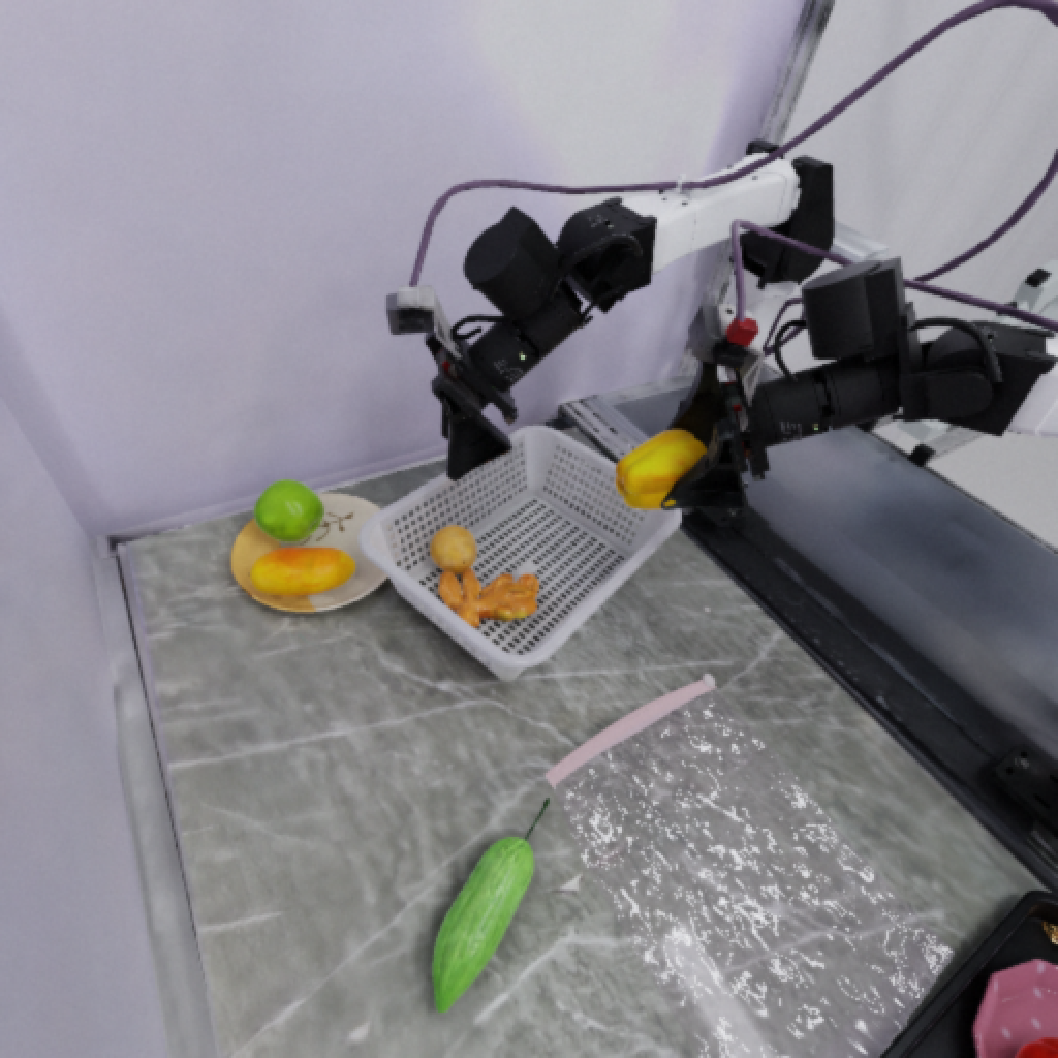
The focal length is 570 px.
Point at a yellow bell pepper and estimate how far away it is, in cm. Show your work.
Pixel: (641, 472)
Edges: (626, 502), (683, 429)
Size in the image = √((683 − 626)² + (502 − 429)²) = 93 px
Real size ≈ 8.9 cm
Depth = focal length × real size / size in the image = 570 × 8.9 / 93 = 54.5 cm
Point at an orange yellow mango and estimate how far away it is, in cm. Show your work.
Pixel: (290, 573)
Edges: (301, 548), (301, 594)
Size in the image = 594 − 548 = 46 px
Real size ≈ 5.5 cm
Depth = focal length × real size / size in the image = 570 × 5.5 / 46 = 68.2 cm
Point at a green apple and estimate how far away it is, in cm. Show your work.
Pixel: (277, 503)
Edges: (265, 489), (310, 535)
Size in the image = √((310 − 265)² + (535 − 489)²) = 64 px
Real size ≈ 7.7 cm
Depth = focal length × real size / size in the image = 570 × 7.7 / 64 = 68.6 cm
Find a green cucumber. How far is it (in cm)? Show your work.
Pixel: (474, 947)
Edges: (463, 889), (514, 915)
Size in the image = √((514 − 463)² + (915 − 889)²) = 57 px
Real size ≈ 4.7 cm
Depth = focal length × real size / size in the image = 570 × 4.7 / 57 = 47.0 cm
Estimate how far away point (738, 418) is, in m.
0.466
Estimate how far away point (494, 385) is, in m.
0.561
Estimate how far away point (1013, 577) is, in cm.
89.2
